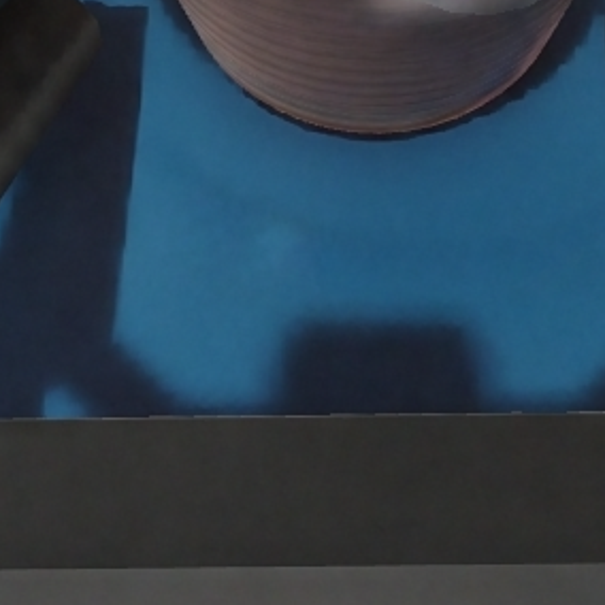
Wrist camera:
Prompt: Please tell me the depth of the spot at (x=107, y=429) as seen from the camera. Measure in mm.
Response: 26

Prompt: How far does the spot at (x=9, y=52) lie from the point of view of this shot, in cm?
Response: 8.6

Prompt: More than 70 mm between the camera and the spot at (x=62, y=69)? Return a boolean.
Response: true

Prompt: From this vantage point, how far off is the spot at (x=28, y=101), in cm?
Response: 8.5

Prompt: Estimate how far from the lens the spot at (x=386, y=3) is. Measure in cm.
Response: 7.9

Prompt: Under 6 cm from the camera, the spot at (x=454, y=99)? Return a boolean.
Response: false

